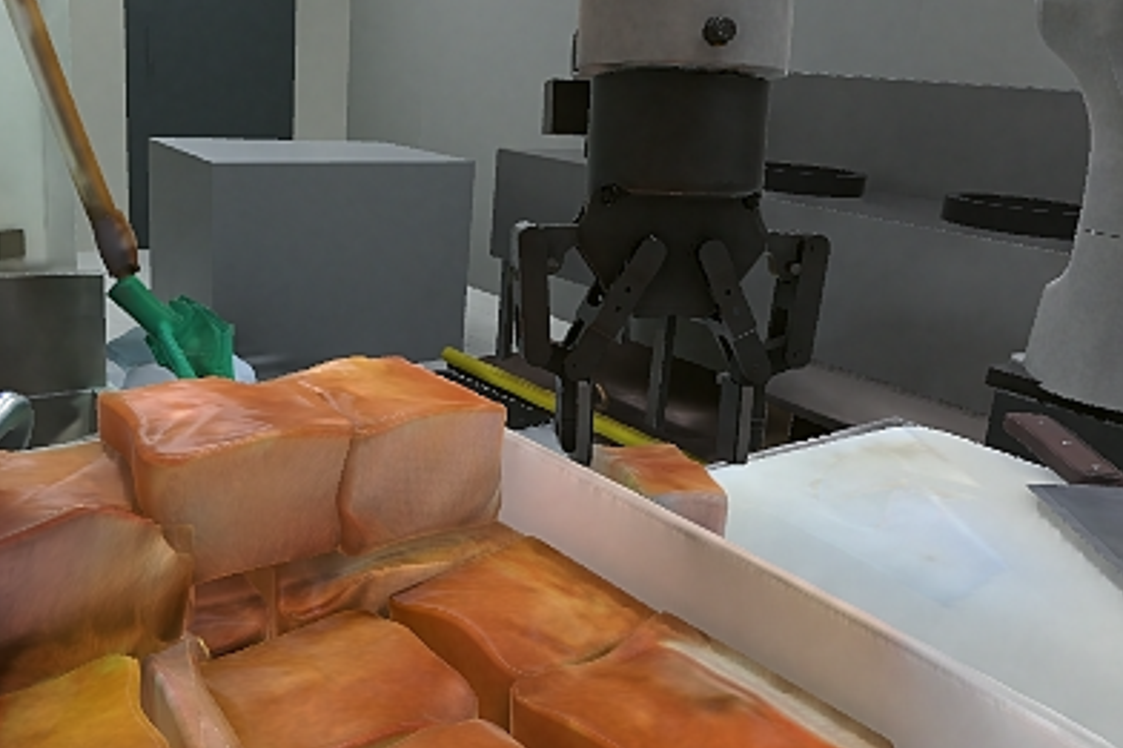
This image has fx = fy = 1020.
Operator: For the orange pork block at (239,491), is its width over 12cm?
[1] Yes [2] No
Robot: 2
